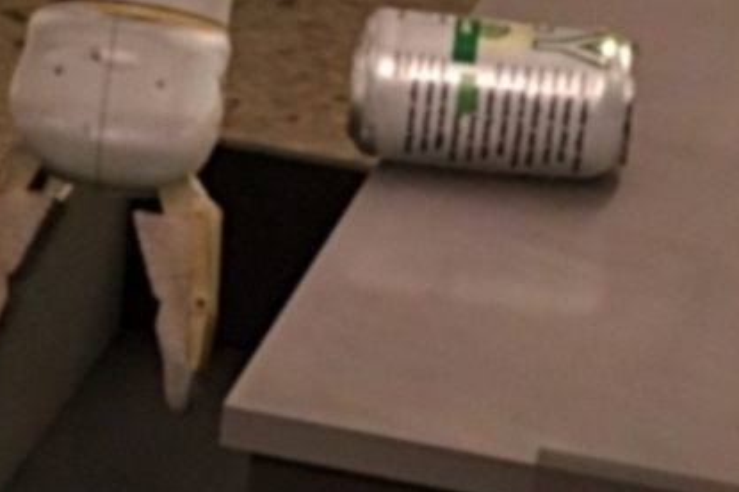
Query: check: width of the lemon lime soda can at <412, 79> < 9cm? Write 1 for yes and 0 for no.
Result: 1
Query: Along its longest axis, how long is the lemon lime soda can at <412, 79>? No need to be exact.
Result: 12cm
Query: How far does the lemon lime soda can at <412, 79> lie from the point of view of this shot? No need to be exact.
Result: 164cm
